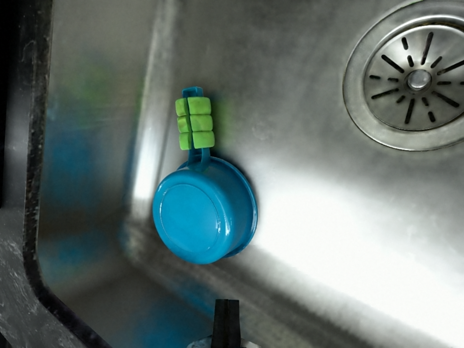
Lining up the fingers on the plastic pan located at (x=190, y=203) means moving them four centimetres left and three centimetres up.
Measured from the fingertips, the sink strainer located at (x=430, y=93) is twenty-four centimetres away.
Weighing the spot at (x=101, y=42) against the spot at (x=348, y=113), the one closer to the hand is the spot at (x=348, y=113).
I need to move sideways to line up with the spot at (x=47, y=293), and the move is seventeen centimetres left.
